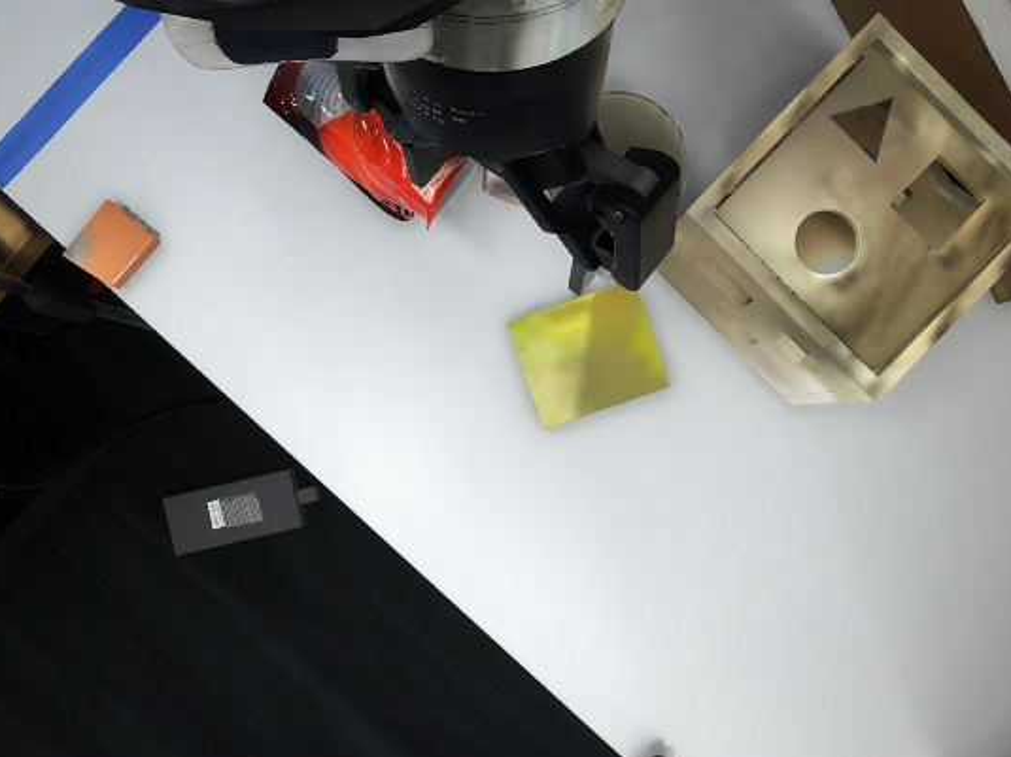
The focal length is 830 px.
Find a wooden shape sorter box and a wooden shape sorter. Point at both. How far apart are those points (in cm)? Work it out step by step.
Wooden shape sorter box: pixel (734, 291), depth: about 48.7 cm
Wooden shape sorter: pixel (915, 270), depth: about 43.3 cm
Gap in the image plane: about 8.2 cm
Depth gap = 48.7 - 43.3 = 5.4 cm
Distance = sqrt(gap in the image plane^2 + depth gap^2) = sqrt(8.2^2 + 5.4^2) = 9.8 cm
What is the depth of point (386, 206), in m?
0.546
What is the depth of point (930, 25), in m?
0.484
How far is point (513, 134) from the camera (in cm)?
26.1
